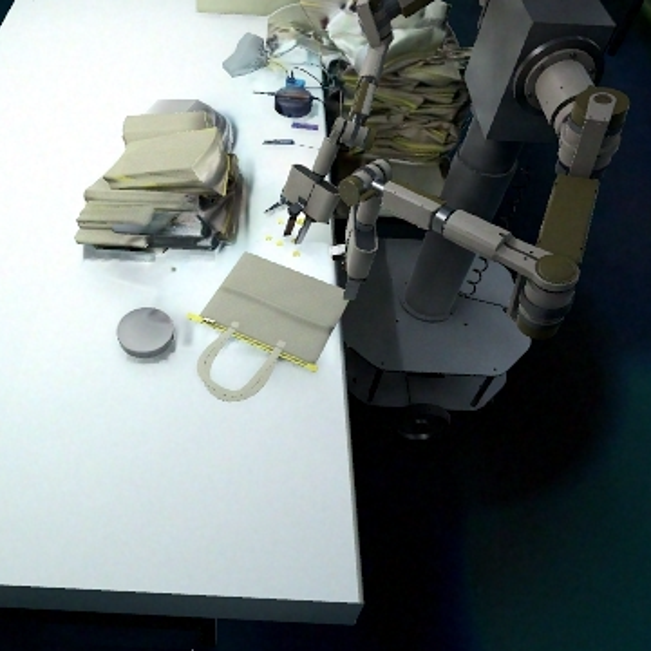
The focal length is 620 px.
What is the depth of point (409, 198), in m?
1.079
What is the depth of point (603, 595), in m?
1.853
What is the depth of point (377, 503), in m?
2.007
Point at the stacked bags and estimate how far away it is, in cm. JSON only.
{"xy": [102, 190], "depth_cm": 158.2}
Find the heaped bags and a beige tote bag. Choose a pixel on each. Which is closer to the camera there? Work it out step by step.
Heaped bags: pixel (402, 53), depth ~ 202.2 cm
Beige tote bag: pixel (293, 301), depth ~ 151.7 cm
Depths: 151.7 < 202.2
Closer to the camera: beige tote bag
